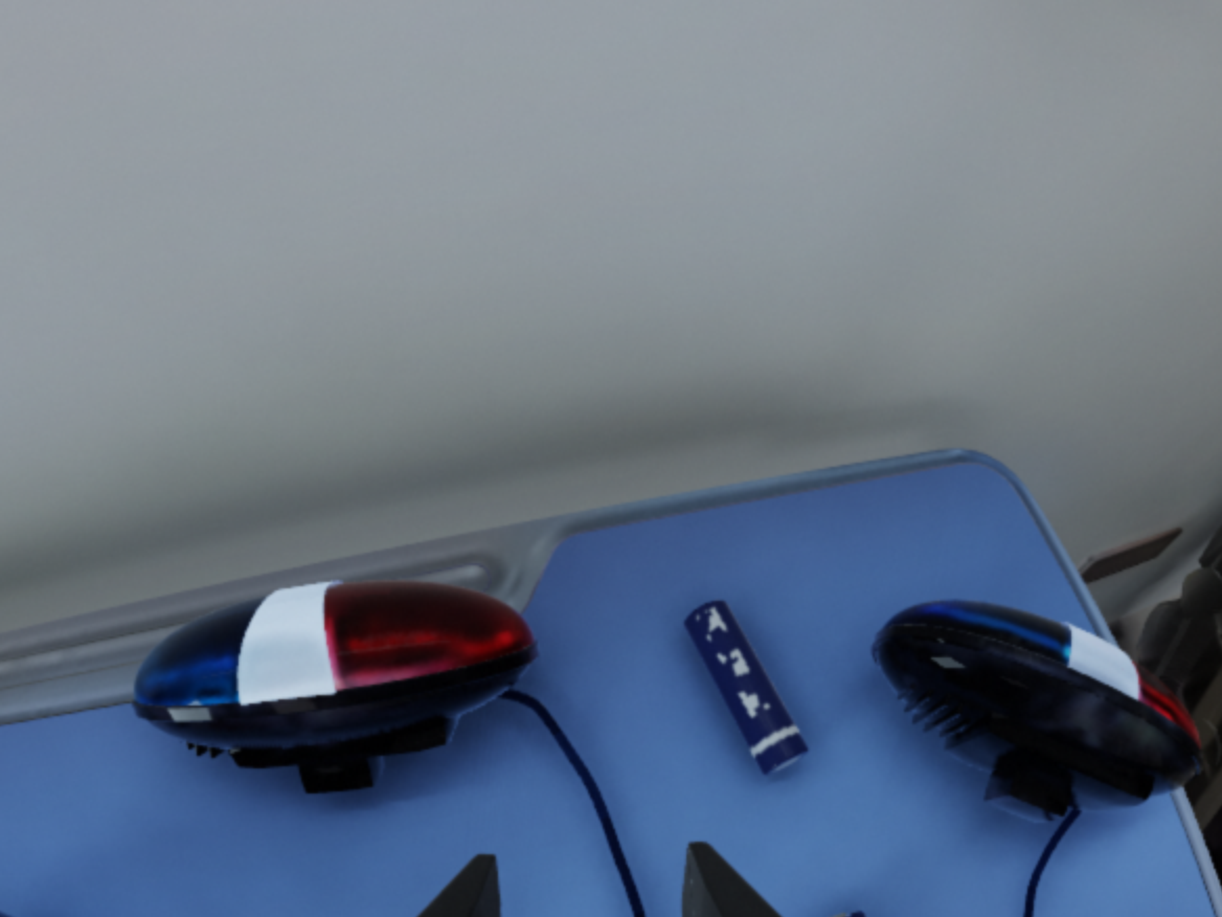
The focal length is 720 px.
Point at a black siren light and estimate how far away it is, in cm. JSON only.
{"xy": [980, 694], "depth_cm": 15.7}
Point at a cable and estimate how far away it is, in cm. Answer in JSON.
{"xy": [635, 903], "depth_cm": 16.4}
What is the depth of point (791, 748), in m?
0.18
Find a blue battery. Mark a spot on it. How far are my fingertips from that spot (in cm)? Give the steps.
Where the fingertips would meet: at (591, 878), depth ≈ 10.5 cm
Blue battery: at (743, 704), depth ≈ 18.5 cm
Forward = object depth - fingertip depth = 18.5 - 10.5 = 8.0 cm
Right of the fingertips ≈ 3.7 cm
Down from the fingertips ≈ -1.2 cm
Total distance = √(forward² + right² + down²) = √(8.0² + 3.7² + (-1.2)²) = 8.9 cm
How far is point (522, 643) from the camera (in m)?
0.17
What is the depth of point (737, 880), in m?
0.09
